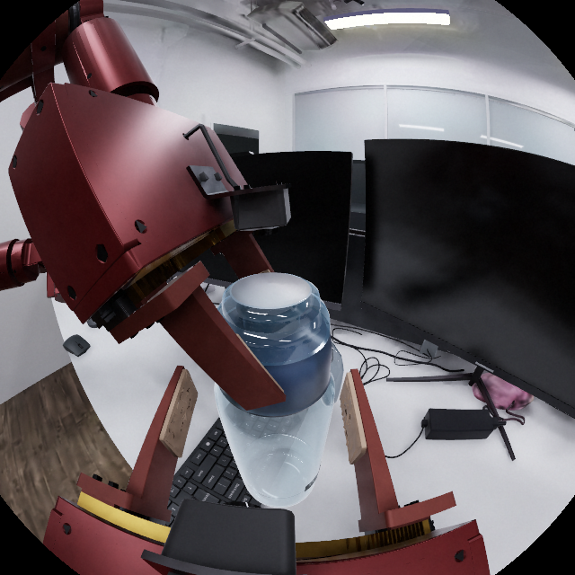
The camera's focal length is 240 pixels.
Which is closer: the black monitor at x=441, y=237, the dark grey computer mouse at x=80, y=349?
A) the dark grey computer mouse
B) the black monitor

B) the black monitor

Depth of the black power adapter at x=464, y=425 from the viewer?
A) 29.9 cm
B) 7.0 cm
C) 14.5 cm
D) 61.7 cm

A) 29.9 cm

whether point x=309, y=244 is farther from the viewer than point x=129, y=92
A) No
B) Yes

B) Yes

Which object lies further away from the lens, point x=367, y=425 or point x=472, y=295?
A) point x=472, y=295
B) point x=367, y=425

A) point x=472, y=295

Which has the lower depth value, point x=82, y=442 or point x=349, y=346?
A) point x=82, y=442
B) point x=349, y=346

B) point x=349, y=346

